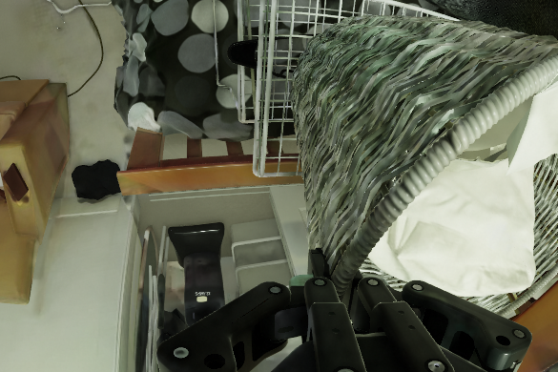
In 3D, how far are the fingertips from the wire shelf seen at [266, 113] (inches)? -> 9.2 in
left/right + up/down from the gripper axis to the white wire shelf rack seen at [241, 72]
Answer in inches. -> left 3.1 in and up 6.7 in
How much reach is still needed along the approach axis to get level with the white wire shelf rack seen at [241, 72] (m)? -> 0.373 m
